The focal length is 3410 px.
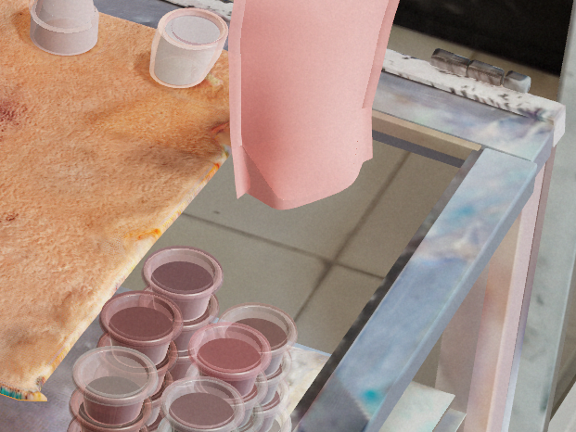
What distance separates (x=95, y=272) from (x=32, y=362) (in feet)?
0.320

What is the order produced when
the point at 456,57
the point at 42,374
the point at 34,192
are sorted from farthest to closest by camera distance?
1. the point at 456,57
2. the point at 34,192
3. the point at 42,374

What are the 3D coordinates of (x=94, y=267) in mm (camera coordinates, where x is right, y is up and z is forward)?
(-121, -32, 2134)

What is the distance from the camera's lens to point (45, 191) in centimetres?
219.2

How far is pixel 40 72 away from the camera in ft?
7.524

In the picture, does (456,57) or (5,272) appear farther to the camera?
(456,57)

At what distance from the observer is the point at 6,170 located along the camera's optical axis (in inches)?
86.87

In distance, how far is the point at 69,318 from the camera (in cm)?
209.3

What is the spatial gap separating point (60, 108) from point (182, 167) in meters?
0.099

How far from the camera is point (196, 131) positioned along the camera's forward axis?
7.399 ft

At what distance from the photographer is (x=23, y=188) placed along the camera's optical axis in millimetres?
2193

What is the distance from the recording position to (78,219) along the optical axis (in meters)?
2.172

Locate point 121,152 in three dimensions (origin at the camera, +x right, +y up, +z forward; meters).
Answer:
(-0.109, 0.042, 2.231)

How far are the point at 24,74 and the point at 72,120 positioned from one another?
0.059 m

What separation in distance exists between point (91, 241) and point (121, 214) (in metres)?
0.034

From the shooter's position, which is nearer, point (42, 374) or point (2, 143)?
point (42, 374)

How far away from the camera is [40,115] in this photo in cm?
225.6
